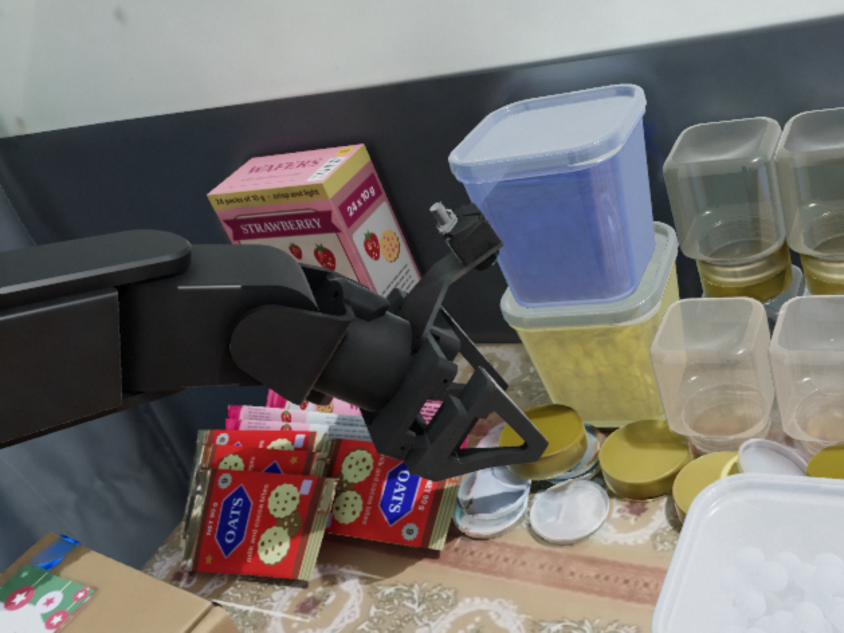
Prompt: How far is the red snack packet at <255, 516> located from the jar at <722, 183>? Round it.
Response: 37 centimetres

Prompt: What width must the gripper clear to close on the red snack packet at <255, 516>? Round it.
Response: 7 centimetres

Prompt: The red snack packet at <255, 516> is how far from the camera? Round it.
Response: 61 centimetres

